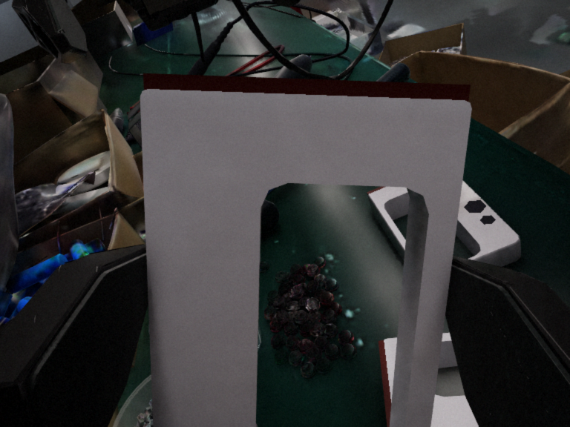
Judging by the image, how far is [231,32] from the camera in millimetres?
1035

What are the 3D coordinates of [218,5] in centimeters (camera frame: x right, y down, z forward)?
(-21.3, -66.8, 139.5)

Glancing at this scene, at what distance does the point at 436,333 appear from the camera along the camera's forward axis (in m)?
0.10

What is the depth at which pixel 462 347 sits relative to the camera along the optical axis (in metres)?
0.09

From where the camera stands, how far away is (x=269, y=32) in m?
0.92

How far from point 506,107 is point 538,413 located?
0.89 metres

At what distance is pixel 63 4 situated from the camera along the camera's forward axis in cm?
16.3

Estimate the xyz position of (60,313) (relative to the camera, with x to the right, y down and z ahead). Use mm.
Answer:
(-33, 15, 63)

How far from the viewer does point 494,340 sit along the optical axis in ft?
0.25

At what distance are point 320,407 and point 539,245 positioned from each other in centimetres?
17.2

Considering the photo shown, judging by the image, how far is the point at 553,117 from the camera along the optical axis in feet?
2.20

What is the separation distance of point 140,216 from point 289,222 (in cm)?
16.5

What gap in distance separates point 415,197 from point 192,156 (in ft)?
0.17

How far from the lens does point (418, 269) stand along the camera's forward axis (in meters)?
0.10

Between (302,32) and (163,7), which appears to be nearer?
(163,7)

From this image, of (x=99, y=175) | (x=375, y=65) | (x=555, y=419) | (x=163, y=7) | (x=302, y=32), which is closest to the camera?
(x=555, y=419)

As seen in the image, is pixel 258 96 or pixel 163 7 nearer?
pixel 258 96
